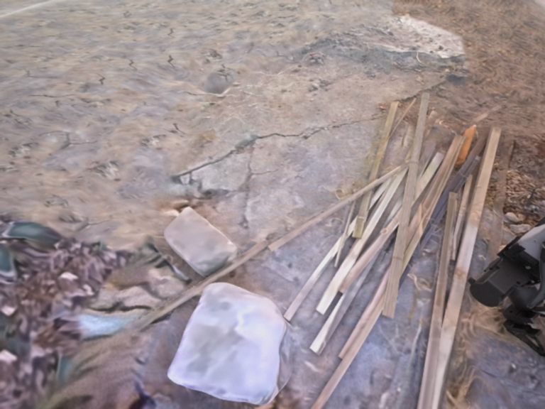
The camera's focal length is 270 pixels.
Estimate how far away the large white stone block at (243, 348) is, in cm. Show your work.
Actual span ≈ 26.7 cm
Endpoints: (186, 326), (292, 367)
Span in the image = √((292 - 186)² + (367 - 326)²) = 114 px
Depth = focal length × actual span / span in the image = 270 × 26.7 / 114 = 63.2 cm
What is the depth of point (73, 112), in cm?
126.3
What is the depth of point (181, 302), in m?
0.702
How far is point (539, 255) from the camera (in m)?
0.516
